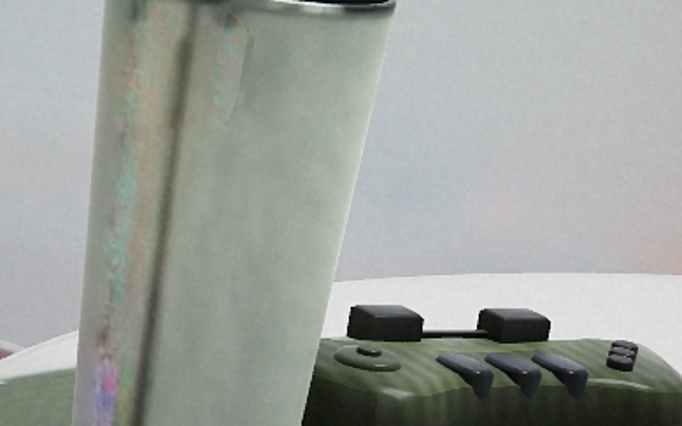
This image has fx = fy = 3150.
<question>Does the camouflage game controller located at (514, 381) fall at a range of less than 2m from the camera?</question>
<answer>yes</answer>
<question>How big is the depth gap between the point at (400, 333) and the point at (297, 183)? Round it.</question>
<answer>Close to 0.15m.</answer>
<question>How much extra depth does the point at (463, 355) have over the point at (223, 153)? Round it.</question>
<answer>by 0.15m</answer>
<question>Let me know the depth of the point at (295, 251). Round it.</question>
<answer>Its depth is about 0.88m.</answer>
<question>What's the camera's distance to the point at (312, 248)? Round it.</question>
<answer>Estimated at 0.89m.</answer>
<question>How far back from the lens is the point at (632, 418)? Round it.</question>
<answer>Depth: 1.02m.</answer>
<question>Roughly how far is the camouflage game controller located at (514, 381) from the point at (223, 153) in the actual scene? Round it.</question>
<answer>Roughly 0.18m in a straight line.</answer>
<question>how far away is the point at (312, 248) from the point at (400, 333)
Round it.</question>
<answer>I'd say 0.14m.</answer>
